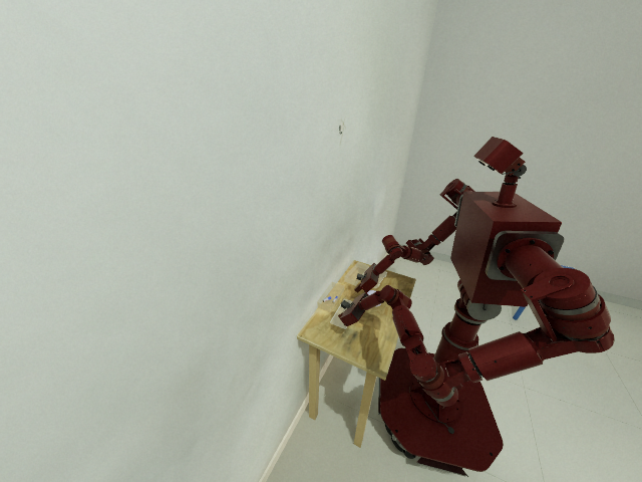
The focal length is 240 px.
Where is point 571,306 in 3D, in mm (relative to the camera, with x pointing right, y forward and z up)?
(472, 460, -124)

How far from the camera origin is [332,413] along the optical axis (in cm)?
143.3

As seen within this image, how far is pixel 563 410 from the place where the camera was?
147.7 centimetres

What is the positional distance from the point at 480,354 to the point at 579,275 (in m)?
0.258

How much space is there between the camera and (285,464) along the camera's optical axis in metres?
1.223

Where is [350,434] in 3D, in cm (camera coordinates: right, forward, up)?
(16.3, 134.2, -106.3)

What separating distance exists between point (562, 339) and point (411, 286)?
0.857 metres

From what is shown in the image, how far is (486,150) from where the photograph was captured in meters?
0.733

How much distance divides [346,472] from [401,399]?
0.437 m

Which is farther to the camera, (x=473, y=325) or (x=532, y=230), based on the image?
(x=473, y=325)

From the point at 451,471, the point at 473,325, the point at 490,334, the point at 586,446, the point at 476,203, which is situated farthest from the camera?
the point at 490,334

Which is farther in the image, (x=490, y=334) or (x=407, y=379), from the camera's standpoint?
(x=490, y=334)

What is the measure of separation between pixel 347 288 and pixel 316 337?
369mm

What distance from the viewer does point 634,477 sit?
1.211 m

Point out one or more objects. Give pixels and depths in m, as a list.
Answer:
- clear plastic box [334, 291]: 1.316 m

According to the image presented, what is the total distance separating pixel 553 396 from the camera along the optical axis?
154.9 cm

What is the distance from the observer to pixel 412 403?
4.191ft

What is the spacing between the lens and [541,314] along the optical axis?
50.0cm
